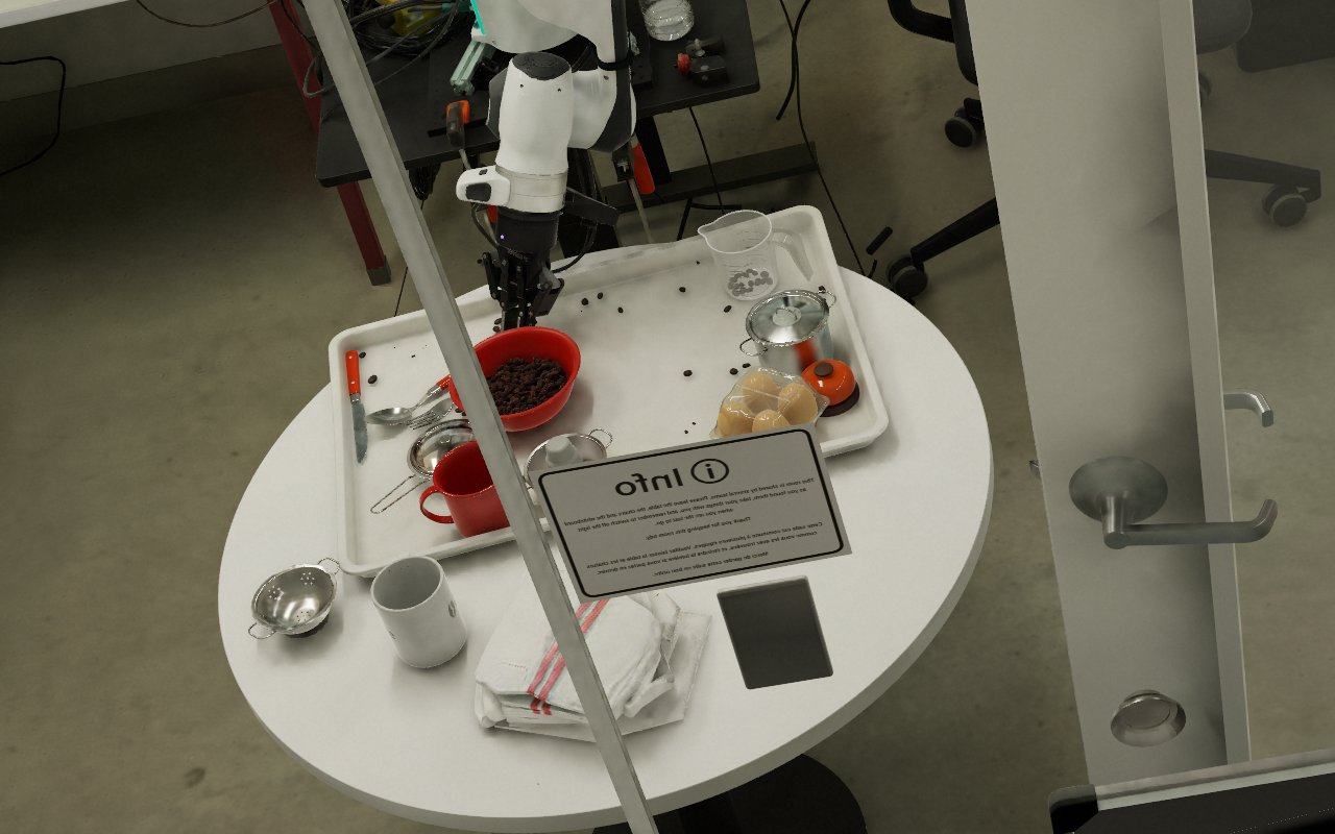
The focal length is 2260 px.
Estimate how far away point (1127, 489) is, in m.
2.042
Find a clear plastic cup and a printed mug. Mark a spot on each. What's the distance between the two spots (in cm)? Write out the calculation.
Clear plastic cup: at (739, 251), depth: about 272.3 cm
Printed mug: at (420, 613), depth: about 240.5 cm
Difference in the image plane: about 53.9 cm
Depth difference = 272.3 - 240.5 = 31.8 cm
Distance = sqrt(difference in the image plane^2 + depth difference^2) = sqrt(53.9^2 + 31.8^2) = 62.6 cm
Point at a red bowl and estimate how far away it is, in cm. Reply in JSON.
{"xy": [528, 349], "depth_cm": 276.7}
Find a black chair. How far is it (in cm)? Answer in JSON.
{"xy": [960, 230], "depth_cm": 378.4}
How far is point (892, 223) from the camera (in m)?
3.996
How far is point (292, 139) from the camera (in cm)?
463.4
